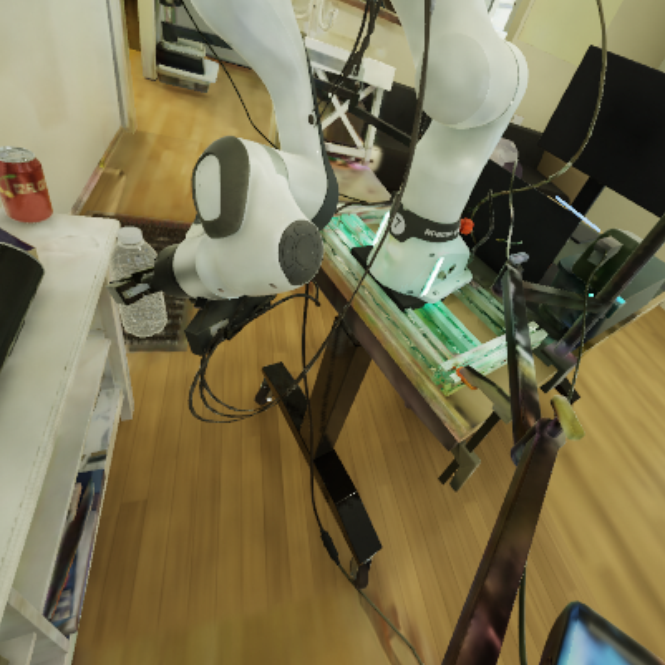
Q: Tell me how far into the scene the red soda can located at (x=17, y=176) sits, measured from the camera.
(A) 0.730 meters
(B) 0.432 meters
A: (A) 0.730 meters
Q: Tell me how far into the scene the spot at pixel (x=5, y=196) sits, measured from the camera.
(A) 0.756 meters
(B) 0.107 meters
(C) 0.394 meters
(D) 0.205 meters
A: (A) 0.756 meters
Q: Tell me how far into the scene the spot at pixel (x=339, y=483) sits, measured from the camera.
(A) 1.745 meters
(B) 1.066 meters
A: (B) 1.066 meters
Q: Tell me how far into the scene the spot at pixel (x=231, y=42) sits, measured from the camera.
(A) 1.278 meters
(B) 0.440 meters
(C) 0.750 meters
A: (B) 0.440 meters
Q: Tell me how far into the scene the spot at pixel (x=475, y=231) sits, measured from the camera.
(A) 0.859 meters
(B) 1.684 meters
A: (A) 0.859 meters
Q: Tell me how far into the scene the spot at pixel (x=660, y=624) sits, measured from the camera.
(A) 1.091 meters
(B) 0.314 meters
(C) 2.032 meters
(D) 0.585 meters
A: (A) 1.091 meters
